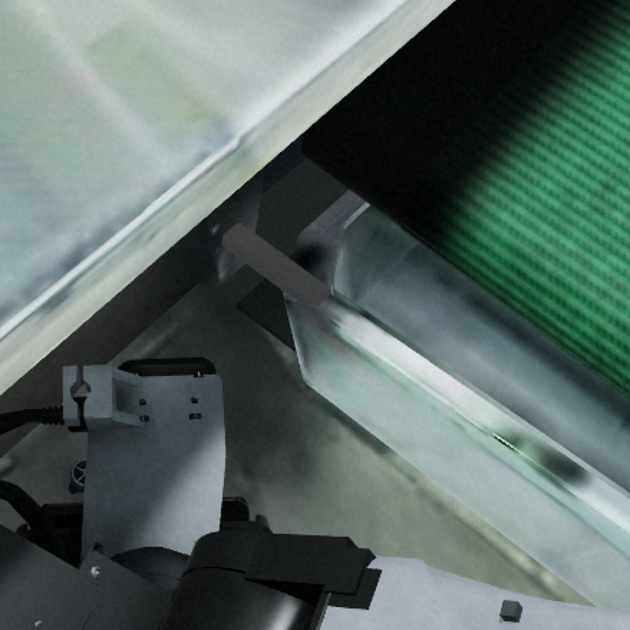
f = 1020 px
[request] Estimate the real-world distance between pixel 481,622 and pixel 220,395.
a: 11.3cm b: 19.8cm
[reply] b
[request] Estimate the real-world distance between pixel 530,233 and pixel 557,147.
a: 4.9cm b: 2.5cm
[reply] a
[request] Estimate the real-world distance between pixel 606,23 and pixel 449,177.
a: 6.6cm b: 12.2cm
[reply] b
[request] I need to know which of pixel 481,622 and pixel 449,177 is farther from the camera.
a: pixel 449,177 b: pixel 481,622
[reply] a
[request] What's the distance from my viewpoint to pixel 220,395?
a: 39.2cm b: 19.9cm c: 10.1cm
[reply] a
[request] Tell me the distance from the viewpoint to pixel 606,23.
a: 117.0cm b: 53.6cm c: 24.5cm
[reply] b
